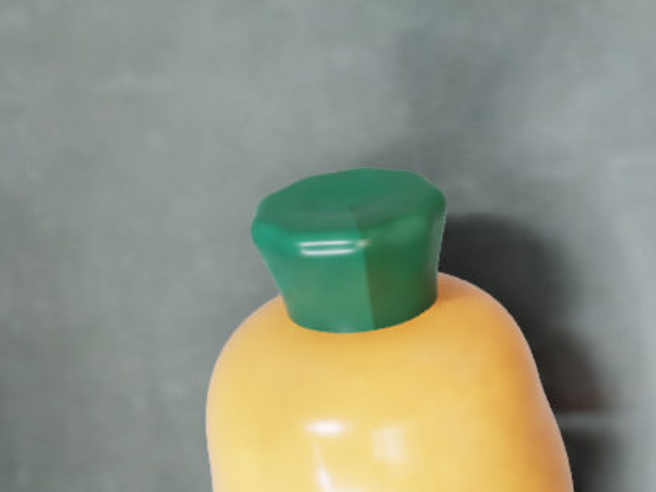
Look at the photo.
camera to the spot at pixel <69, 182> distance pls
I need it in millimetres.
171 millimetres.
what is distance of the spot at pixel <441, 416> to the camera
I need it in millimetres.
112 millimetres.
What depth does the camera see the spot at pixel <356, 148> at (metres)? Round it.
0.15 metres.
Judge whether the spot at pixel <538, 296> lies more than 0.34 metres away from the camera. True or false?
False.
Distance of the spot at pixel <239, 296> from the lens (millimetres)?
163 millimetres.
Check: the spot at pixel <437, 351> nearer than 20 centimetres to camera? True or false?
True.
